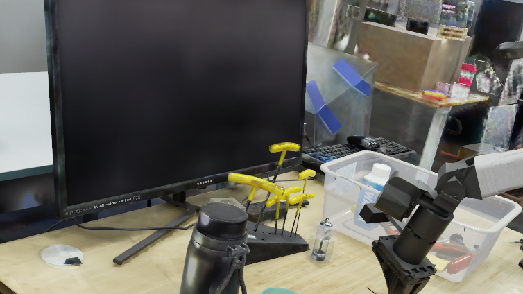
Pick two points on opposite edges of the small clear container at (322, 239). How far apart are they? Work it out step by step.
Real span ≈ 9.3 cm
Endpoints: (316, 262), (328, 218)
Span in pixels = √((328 − 316)² + (262 − 218)²) = 46 px
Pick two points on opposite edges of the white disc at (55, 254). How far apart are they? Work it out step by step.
Real span ≈ 7.7 cm
Endpoints: (38, 254), (83, 254)
Span in pixels = 83 − 38 = 45 px
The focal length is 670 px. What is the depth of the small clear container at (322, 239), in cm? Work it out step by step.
Depth = focal length × real span ÷ span in pixels = 670 × 9.3 ÷ 46 = 135.5 cm
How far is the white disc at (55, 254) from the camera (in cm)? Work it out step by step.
Depth = focal length × real span ÷ span in pixels = 670 × 7.7 ÷ 45 = 114.6 cm
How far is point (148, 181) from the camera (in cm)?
128.6
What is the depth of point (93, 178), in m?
1.183
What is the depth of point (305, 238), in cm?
144.8
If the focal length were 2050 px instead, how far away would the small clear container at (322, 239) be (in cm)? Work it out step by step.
Depth = focal length × real span ÷ span in pixels = 2050 × 9.3 ÷ 46 = 414.5 cm
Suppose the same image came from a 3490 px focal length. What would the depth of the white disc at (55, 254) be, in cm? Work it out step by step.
Depth = focal length × real span ÷ span in pixels = 3490 × 7.7 ÷ 45 = 597.2 cm
